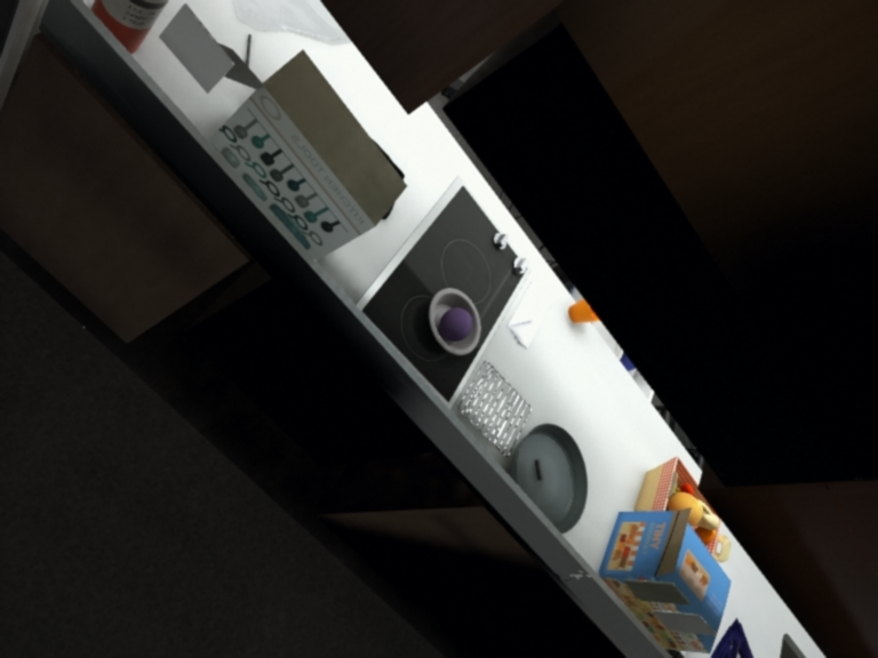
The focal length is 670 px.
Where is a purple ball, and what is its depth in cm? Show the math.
Position in the image: (453, 322)
Opposite edges: (439, 324), (472, 324)
Size in the image = 472 − 439 = 33 px
Actual size ≈ 7.1 cm
Depth = focal length × actual size / size in the image = 670 × 7.1 / 33 = 144.2 cm
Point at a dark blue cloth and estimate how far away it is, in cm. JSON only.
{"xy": [728, 651], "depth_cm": 192.6}
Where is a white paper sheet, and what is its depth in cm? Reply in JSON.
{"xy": [537, 306], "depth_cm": 172.9}
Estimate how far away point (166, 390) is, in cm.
193.5
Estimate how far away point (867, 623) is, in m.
1.145
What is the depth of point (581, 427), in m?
1.739
